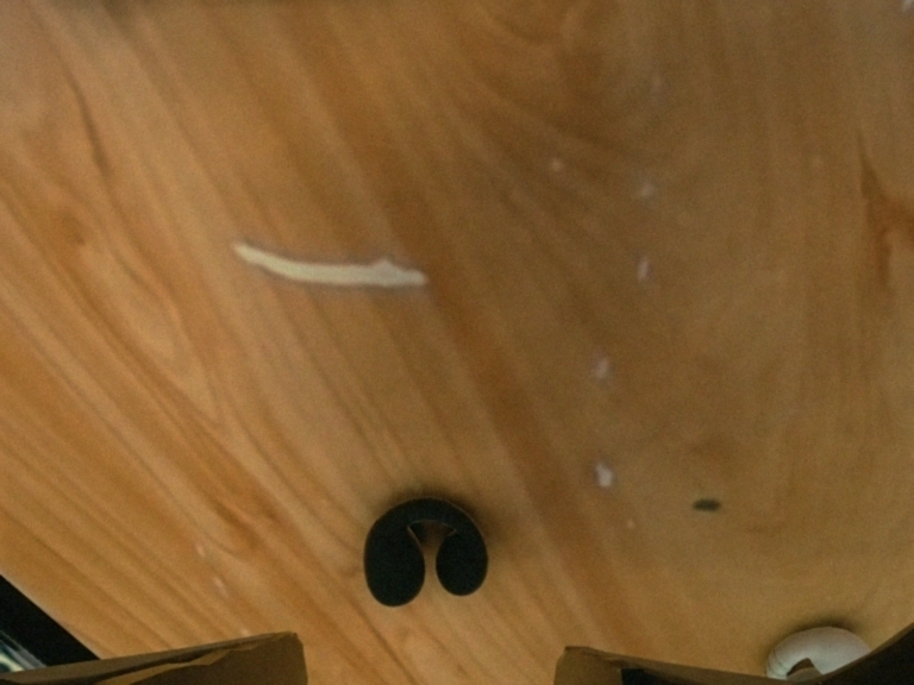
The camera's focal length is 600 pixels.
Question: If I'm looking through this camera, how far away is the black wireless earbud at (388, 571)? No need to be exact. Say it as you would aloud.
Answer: five inches

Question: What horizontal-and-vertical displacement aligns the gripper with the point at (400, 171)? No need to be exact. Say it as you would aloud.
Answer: zero inches to the left, then three inches up

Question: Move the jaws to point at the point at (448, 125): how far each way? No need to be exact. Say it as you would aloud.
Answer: zero inches to the right, then three inches up

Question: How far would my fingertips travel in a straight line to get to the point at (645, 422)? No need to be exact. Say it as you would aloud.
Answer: two inches

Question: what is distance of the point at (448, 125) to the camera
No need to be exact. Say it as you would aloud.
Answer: four inches

